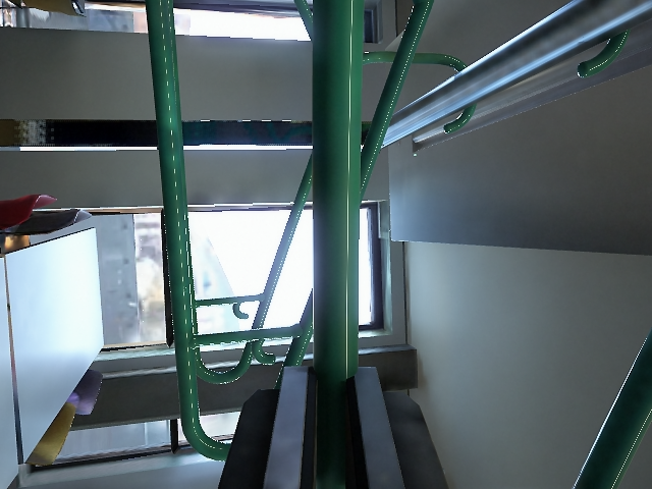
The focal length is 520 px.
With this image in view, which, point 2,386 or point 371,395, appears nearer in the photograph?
point 371,395

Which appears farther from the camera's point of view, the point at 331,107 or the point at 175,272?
the point at 175,272

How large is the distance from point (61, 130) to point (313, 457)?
19.12 inches

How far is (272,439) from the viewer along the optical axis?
0.079 meters

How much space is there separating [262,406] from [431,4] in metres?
0.203

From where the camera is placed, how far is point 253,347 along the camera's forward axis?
0.803 ft

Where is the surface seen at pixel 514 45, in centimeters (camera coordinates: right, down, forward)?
(10.8, -11.4, 29.9)

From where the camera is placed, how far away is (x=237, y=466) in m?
0.078

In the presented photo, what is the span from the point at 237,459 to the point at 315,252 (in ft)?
0.119

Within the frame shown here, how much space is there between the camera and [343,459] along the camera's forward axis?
0.324 feet

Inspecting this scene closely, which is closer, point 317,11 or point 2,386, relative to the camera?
point 317,11

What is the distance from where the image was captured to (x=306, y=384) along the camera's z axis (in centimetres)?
9.3

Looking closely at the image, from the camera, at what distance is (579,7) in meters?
0.248

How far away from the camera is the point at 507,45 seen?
1.009 feet

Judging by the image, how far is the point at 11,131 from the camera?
0.466 metres

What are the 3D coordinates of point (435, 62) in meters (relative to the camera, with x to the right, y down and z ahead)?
(0.083, -0.137, 0.394)
